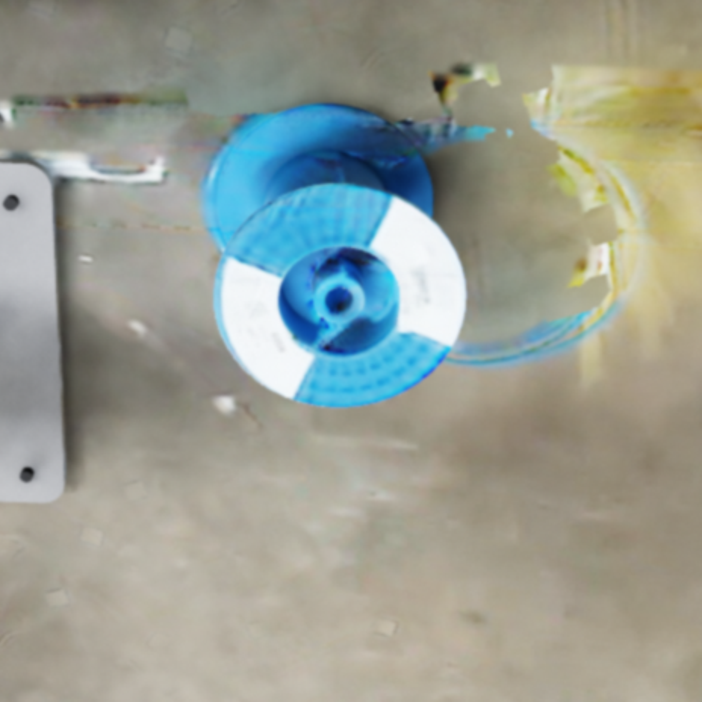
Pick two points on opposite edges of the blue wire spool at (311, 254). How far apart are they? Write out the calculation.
Real size ~ 20.7 cm
Endpoints: (222, 254), (456, 254)
Apparent size = 456 - 222 = 234 px
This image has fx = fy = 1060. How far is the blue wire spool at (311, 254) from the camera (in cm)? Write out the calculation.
Distance = focal length * real size / apparent size = 1060 * 20.7 / 234 = 93.8 cm
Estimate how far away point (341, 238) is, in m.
0.932
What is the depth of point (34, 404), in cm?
126.8
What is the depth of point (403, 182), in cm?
117.4
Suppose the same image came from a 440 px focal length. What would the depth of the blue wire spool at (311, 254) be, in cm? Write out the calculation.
Distance = focal length * real size / apparent size = 440 * 20.7 / 234 = 38.9 cm
